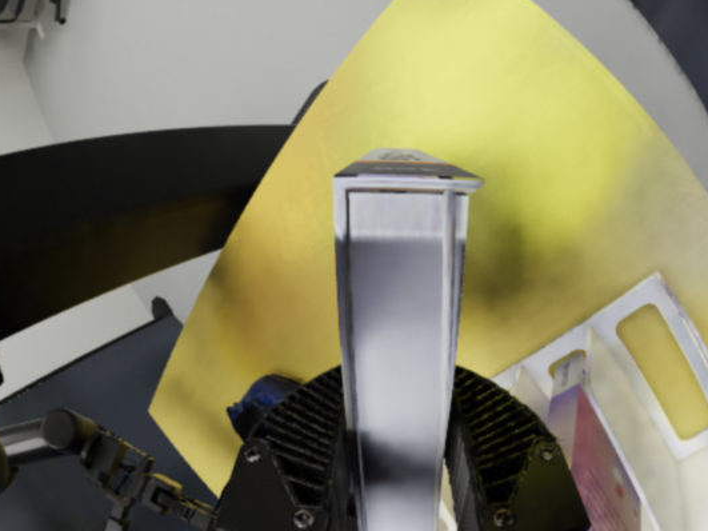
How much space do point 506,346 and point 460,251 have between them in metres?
0.343

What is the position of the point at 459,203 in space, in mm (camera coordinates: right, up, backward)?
(22, 13, -81)

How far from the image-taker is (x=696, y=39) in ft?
1.597

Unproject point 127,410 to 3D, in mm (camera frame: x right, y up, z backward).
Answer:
(-1045, -627, -1517)

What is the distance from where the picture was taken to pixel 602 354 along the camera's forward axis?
0.297 meters

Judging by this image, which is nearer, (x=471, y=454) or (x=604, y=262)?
(x=471, y=454)

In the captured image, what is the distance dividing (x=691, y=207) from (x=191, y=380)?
851 millimetres

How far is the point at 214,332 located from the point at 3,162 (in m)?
0.434

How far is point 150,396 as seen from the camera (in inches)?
64.25

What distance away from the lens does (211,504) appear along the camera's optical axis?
1.349 meters

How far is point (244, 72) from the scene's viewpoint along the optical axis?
1383mm

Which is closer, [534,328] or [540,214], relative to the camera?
[540,214]

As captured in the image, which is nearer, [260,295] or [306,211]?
[306,211]

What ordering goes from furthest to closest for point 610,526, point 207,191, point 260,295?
point 260,295, point 207,191, point 610,526

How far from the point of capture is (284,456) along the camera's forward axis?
0.090 m

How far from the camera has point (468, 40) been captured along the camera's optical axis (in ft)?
1.056

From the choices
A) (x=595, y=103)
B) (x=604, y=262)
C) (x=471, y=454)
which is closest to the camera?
(x=471, y=454)

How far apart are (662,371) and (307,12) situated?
140.1 centimetres

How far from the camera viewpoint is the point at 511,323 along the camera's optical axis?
37.8 cm

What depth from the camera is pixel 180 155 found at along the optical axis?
20.43 inches

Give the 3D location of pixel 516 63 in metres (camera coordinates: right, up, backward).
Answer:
(0.142, 0.186, -0.307)

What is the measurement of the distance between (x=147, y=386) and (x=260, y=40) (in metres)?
1.582

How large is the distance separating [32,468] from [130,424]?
508mm
